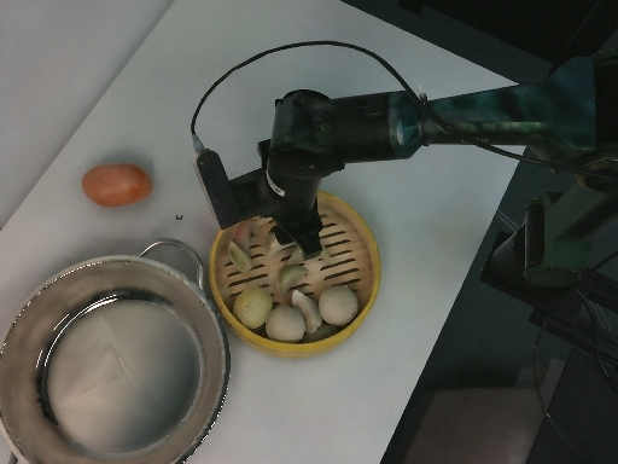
Based on this photo, what's the distance between the yellow green round food at (249, 311) and the beige round bun at (339, 305)? -> around 11.3 cm
Depth estimate for the potato at (108, 189), please. -> around 82.4 cm
depth of the pale green dumpling at (238, 257) -> around 81.5 cm
How far do you reckon the pale green dumpling at (238, 257) is from the yellow rimmed steamer basket at (342, 216)? -> around 15.5 cm
I'm trying to tell which is farther from the camera, the yellow rimmed steamer basket at (342, 216) or point (514, 115). -> the yellow rimmed steamer basket at (342, 216)
